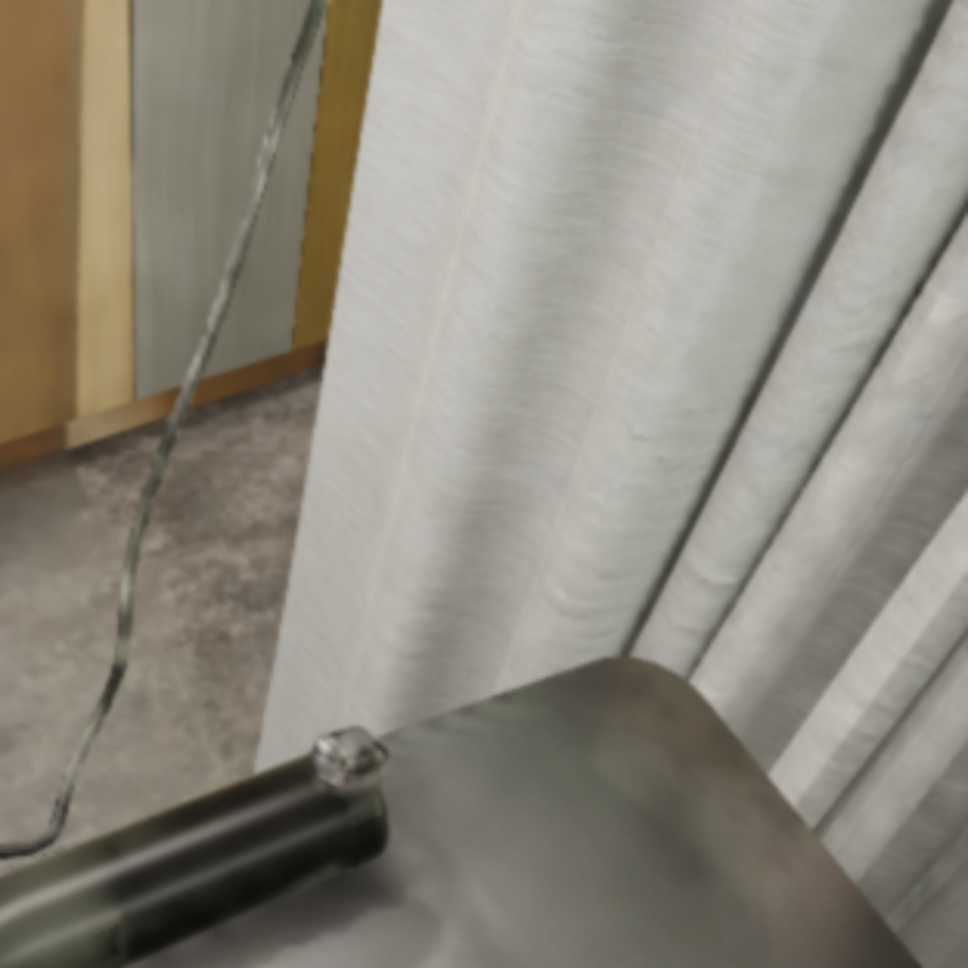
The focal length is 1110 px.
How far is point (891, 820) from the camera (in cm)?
63.7
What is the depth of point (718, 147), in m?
0.53
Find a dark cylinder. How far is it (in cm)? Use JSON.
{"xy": [193, 882], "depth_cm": 33.2}
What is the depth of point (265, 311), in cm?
186.7
